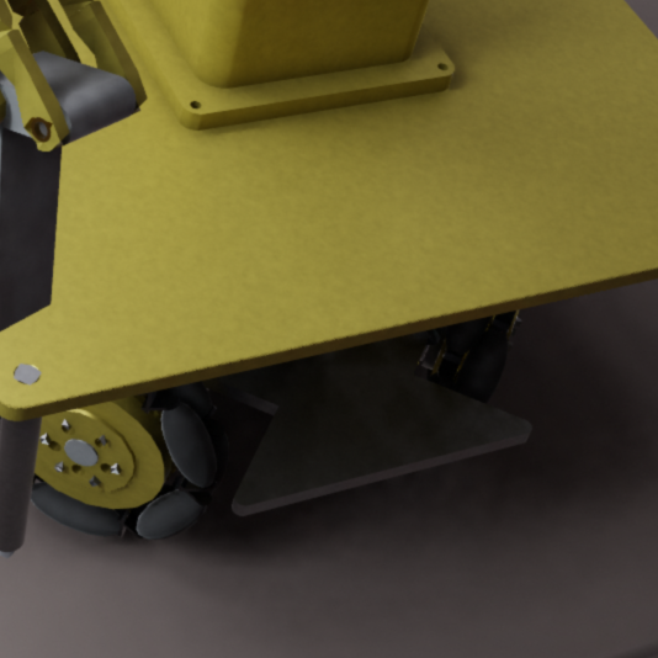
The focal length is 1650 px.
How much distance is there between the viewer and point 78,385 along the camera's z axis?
30.55 inches

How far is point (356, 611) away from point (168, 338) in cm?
33.1

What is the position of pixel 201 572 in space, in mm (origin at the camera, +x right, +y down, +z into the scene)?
(-83, 158, 1063)

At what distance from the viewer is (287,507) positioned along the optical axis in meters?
1.11

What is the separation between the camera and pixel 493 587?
1.11 metres

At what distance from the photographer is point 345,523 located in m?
1.12

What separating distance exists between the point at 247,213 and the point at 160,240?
0.177 feet

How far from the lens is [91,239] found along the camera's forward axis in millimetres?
843

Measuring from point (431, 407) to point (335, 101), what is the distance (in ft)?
0.64

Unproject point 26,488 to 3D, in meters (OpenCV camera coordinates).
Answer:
(-0.154, 0.081, 0.828)

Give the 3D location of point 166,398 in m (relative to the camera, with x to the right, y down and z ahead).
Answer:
(-0.094, 0.040, 0.946)

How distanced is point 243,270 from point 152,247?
0.05 m

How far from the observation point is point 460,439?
3.246 ft

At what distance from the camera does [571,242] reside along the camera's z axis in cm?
92.3

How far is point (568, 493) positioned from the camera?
117.8cm

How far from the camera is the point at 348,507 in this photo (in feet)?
3.69

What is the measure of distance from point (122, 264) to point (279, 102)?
154 millimetres
